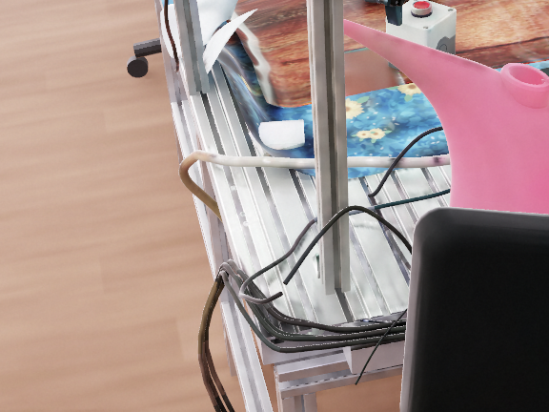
<question>what depth is the pink watering can at 490,114 at
(in m)</question>
<answer>1.26 metres.</answer>
<question>What's the camera depth reading for the point at 472,35? (in m)</question>
<answer>It's 1.80 metres away.</answer>
<question>What's the camera's distance to the point at 244,411? (in m)</question>
<answer>2.26 metres.</answer>
<question>What's the as-the-crow-flies distance from the pink watering can at 490,114 to the point at 244,411? (in m)</question>
<answer>Somewhere around 1.14 metres.</answer>
<question>Can you tell how far the point at 187,123 is from the camera? (in m)</question>
<answer>The depth is 2.72 metres.</answer>
<question>Which object, the point at 376,59 or the point at 239,214, has more distance to the camera?</question>
<answer>The point at 376,59, it's more distant.</answer>
